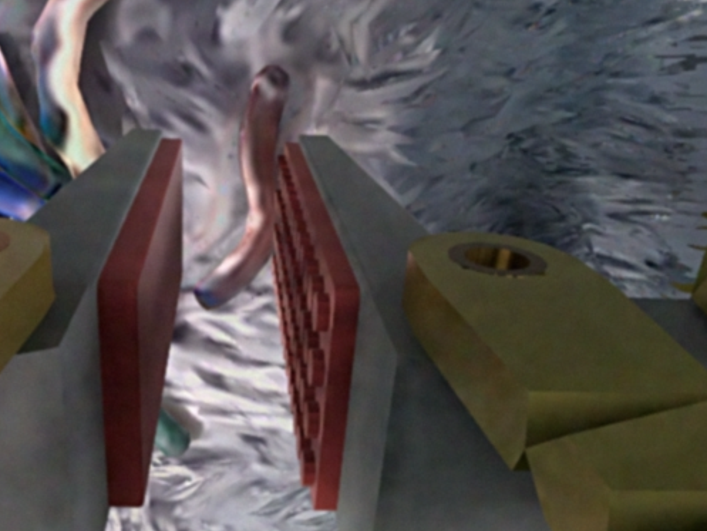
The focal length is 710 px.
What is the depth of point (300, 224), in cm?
7.4
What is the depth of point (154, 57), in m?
0.134
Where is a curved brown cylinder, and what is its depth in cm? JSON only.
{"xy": [252, 251], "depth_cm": 14.3}
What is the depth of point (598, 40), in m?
0.239
